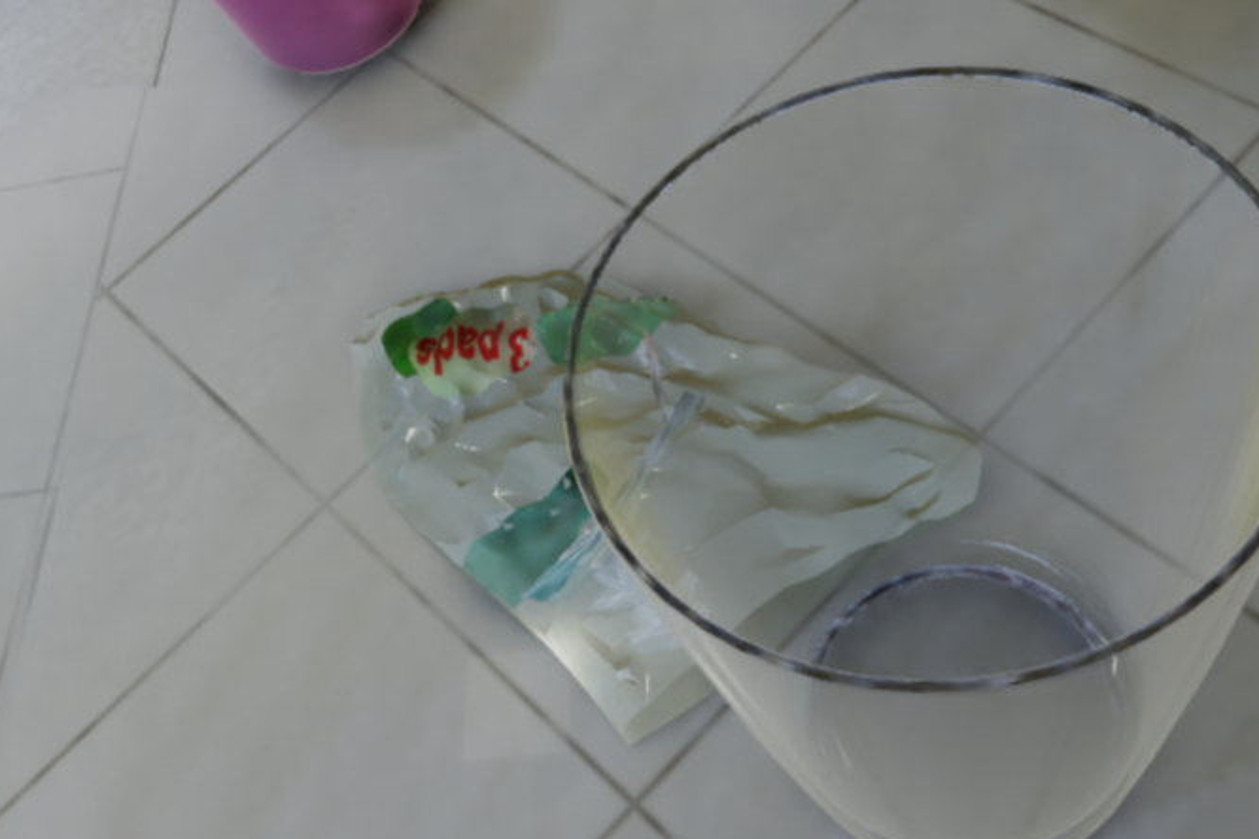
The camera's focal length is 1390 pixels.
Give me the depth of the tall clear container. Report lengths in cm. -> 23 centimeters
Grasp planning: width of the tall clear container in cm? -> 9 centimeters
